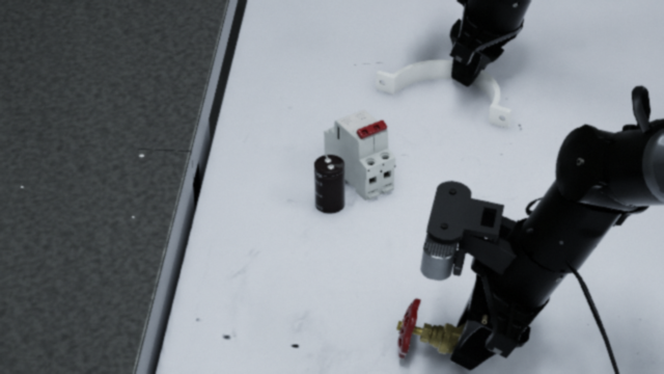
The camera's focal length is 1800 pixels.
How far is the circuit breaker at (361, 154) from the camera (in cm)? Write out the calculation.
Physical size: about 8.1 cm
Edge pixels: (346, 116), (378, 196)
Size in the image = sqrt((378 - 346)^2 + (196 - 116)^2) = 86 px
Depth = focal length * physical size / size in the image = 1800 * 8.1 / 86 = 169.5 cm
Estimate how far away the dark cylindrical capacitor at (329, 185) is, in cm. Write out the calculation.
Physical size: about 5.5 cm
Edge pixels: (329, 155), (329, 213)
Size in the image = 213 - 155 = 58 px
Depth = focal length * physical size / size in the image = 1800 * 5.5 / 58 = 170.7 cm
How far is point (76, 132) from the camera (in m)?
1.627
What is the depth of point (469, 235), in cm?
142.2
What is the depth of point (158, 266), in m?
1.478
